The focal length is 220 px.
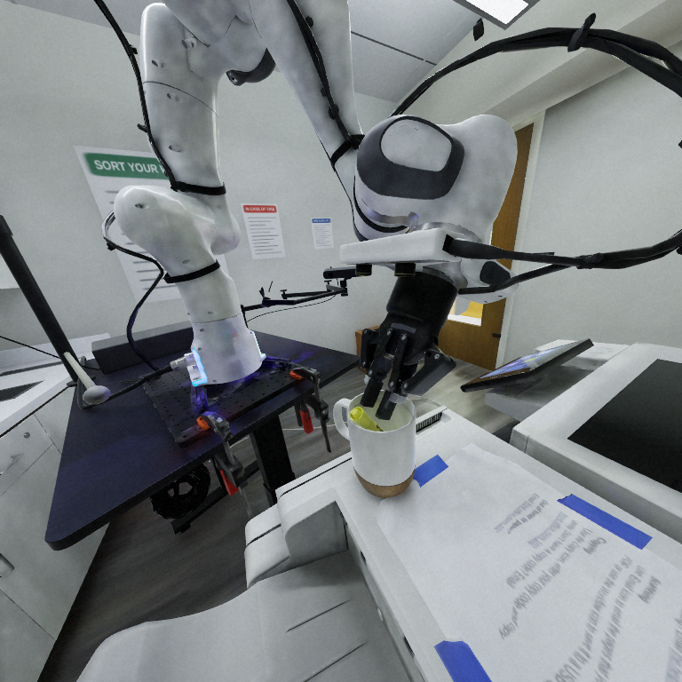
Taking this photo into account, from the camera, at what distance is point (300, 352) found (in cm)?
73.9

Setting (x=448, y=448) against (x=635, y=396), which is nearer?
(x=448, y=448)

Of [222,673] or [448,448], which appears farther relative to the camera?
[448,448]

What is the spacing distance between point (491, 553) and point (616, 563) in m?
0.110

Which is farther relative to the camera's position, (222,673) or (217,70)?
(217,70)

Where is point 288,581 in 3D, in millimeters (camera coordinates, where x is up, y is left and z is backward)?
(-294, 65, -270)

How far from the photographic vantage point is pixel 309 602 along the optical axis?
256 millimetres

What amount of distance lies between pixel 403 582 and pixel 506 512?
0.478ft

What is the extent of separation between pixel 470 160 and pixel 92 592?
197.9 cm

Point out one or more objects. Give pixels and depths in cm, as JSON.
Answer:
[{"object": "drawer", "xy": [30, 439], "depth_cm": 90.7}]

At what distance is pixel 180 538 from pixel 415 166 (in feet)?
5.908

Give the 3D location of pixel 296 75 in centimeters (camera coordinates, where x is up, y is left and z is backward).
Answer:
(34.0, 5.7, -28.2)

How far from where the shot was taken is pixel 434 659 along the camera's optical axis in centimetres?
17.1

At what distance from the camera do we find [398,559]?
0.230 m

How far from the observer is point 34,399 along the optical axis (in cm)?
97.0

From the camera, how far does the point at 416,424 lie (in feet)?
1.367

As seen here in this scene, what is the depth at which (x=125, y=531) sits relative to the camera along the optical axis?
1227 mm

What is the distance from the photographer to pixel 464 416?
1831 mm
